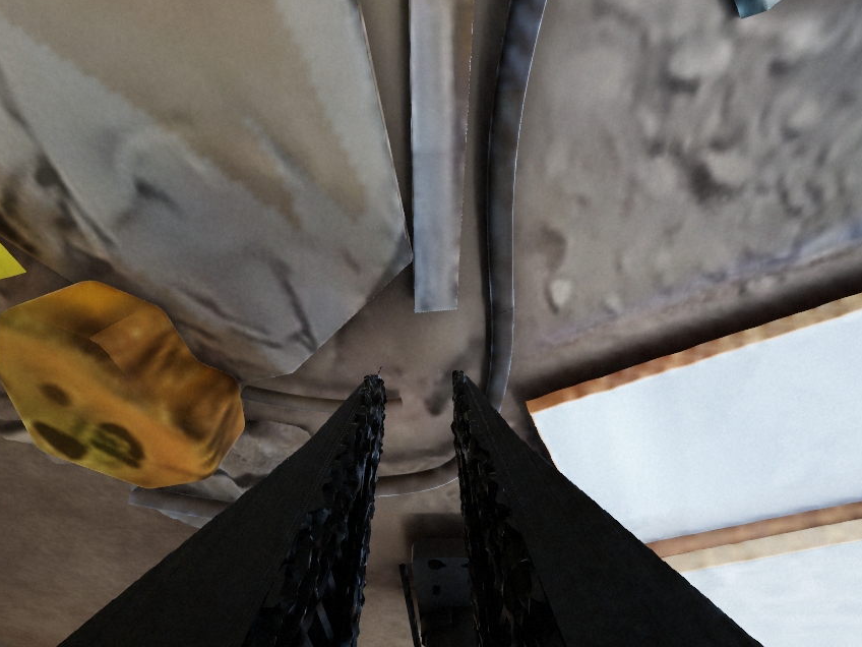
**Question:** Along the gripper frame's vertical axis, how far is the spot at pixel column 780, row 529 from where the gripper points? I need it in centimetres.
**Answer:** Down: 12.1 cm.

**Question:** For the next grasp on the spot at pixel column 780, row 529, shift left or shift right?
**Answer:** Right.

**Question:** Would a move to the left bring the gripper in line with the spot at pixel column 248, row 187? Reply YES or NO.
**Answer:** YES.

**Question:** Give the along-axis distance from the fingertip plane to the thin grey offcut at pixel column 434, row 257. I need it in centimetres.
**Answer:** About 3.8 cm.

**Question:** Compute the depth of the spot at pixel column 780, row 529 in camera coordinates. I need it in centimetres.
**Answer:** About 16.6 cm.

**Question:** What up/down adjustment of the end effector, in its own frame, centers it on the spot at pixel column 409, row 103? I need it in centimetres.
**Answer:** Up: 8.1 cm.

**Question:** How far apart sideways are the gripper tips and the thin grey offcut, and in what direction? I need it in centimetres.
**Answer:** Right: 0.6 cm.

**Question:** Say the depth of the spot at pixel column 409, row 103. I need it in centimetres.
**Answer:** About 10.3 cm.

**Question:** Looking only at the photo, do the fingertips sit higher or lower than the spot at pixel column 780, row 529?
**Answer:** Higher.

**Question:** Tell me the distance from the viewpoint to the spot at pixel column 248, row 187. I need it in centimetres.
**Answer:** About 10.7 cm.

